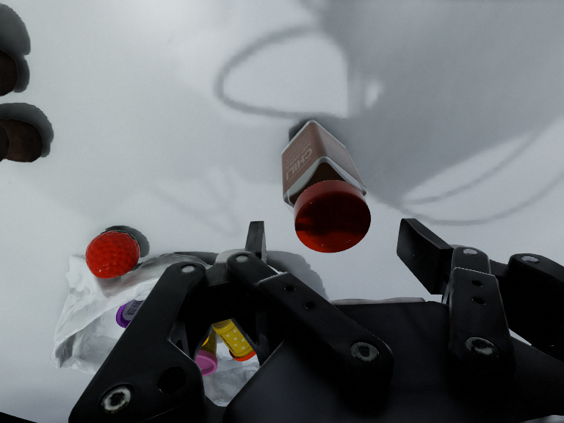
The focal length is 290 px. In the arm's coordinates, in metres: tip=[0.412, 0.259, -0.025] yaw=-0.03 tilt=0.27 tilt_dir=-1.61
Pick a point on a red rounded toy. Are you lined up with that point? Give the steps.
Red rounded toy: pixel (114, 250)
Spot straight below the gripper: (327, 225)
Error right in the image ~ -0.178 m
Error up in the image ~ -0.088 m
Image right, in the arm's axes = (cos(yaw), sin(yaw)) = (cos(-0.03), sin(-0.03)) = (1.000, -0.030)
Image up, in the arm's axes = (-sin(yaw), cos(yaw)) = (0.030, 1.000)
Move = error right * image right + error up * image up = -0.178 * (1.000, -0.030) + (-0.088) * (0.030, 1.000) = (-0.181, -0.083) m
New position = tip + move = (0.412, 0.259) + (-0.181, -0.083) = (0.231, 0.176) m
Distance to move = sqrt((-0.181)**2 + (-0.083)**2) = 0.199 m
Lined up (within 0.02 m)? 0.199 >= 0.02, so no
